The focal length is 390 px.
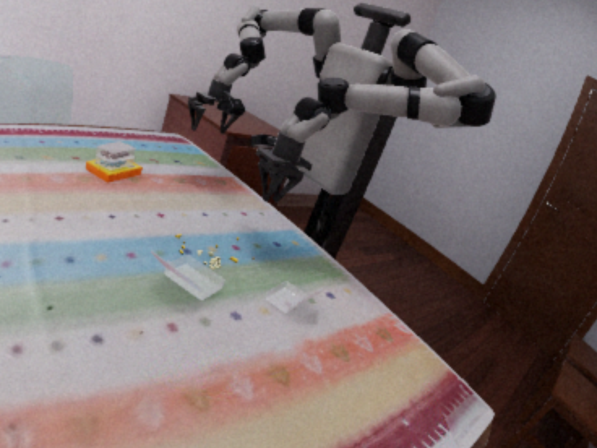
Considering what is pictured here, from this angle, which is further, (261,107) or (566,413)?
(261,107)

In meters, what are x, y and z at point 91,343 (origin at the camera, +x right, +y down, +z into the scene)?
(-0.280, 0.162, 0.456)

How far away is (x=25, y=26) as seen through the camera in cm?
137.3

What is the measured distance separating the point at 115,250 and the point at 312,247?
487mm

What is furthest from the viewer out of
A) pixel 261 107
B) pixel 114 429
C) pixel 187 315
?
pixel 261 107

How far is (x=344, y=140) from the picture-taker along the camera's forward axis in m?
1.040

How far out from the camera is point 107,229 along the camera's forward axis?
709 mm

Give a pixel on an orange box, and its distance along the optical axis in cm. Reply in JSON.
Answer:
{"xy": [91, 164], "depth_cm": 89.0}

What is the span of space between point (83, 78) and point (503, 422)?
2918mm

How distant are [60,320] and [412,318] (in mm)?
2237

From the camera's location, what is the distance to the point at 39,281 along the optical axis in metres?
0.508

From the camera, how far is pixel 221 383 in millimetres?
489

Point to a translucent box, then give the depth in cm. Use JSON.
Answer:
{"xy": [197, 280], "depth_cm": 67.7}

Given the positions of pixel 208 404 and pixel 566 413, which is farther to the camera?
pixel 566 413

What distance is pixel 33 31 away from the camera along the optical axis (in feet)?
4.642

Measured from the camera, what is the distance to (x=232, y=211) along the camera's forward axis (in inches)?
39.08

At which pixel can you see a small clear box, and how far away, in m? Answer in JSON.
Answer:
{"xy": [296, 296], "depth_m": 0.749}

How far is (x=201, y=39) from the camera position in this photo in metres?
2.052

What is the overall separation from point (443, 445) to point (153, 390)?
1.470 feet

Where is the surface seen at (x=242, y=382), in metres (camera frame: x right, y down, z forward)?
(-0.076, 0.222, 0.506)
